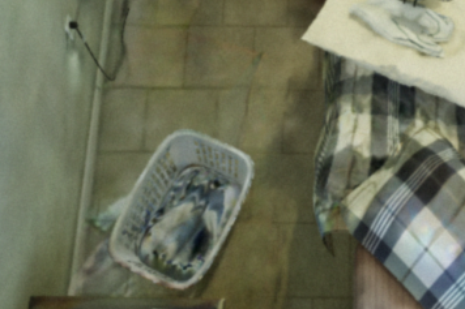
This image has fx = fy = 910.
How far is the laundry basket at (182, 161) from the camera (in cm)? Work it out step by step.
Physical span ≈ 60.7 cm
Edge pixels: (146, 278), (215, 139)
Span in the image = √((215 − 146)² + (278 − 139)²) = 155 px
Depth = focal length × physical span ÷ span in the image = 910 × 60.7 ÷ 155 = 356.4 cm
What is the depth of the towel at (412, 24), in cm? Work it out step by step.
Physical span ≈ 35.4 cm
Edge pixels: (357, 4), (449, 39)
Span in the image = √((449 − 357)² + (39 − 4)²) = 98 px
Depth = focal length × physical span ÷ span in the image = 910 × 35.4 ÷ 98 = 328.7 cm
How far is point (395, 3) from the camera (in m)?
3.283
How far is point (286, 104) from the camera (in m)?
4.011
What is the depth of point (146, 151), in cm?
391.9
